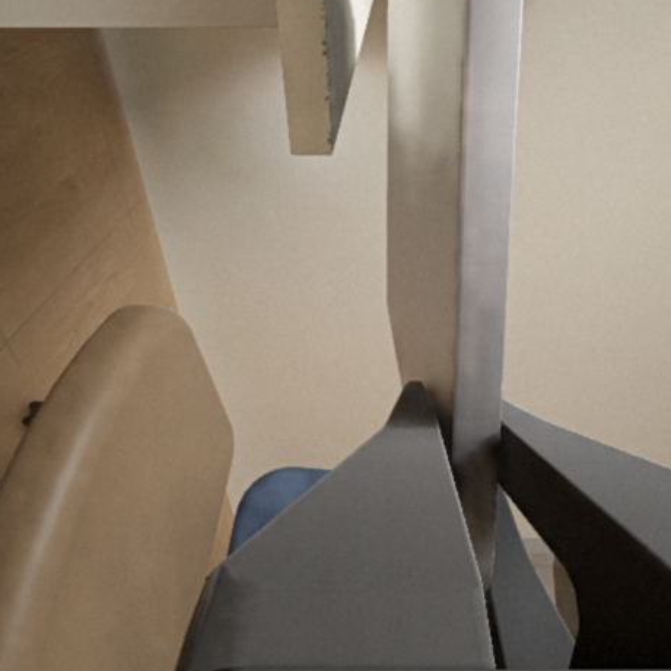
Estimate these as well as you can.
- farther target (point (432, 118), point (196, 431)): point (196, 431)
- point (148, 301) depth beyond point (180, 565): 0.91 meters
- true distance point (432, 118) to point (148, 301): 1.79 meters
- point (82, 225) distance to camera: 1.37 meters
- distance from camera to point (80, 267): 1.38 meters
